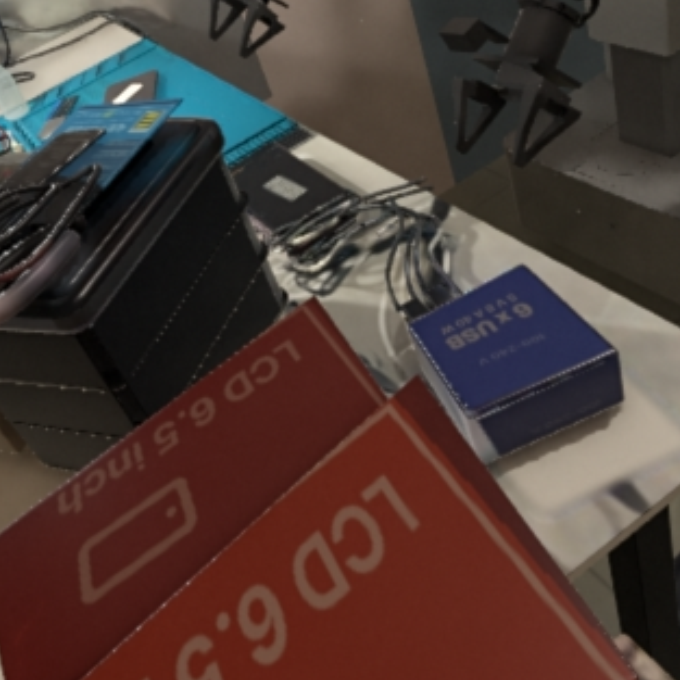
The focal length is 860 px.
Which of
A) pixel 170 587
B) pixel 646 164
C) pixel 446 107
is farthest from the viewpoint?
pixel 446 107

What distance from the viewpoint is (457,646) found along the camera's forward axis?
13.02 inches

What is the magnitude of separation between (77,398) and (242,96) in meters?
0.565

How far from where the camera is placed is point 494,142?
80.05 inches

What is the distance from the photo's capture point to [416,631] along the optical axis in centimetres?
33.9

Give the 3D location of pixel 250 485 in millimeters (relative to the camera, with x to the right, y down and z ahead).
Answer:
(-46, 71, 432)

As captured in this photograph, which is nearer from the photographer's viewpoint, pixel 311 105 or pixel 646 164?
pixel 646 164

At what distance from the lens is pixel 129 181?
551 millimetres

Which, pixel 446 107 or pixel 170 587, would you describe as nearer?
pixel 170 587

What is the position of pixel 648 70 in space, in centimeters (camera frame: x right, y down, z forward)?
(49.6, -44.3, 140.9)

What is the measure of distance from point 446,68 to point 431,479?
1.622m

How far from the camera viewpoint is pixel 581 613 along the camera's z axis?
327mm

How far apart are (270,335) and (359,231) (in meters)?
0.229

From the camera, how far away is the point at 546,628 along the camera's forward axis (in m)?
0.326

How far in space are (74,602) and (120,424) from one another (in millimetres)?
153

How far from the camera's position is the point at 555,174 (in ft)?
5.154

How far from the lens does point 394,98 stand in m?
1.827
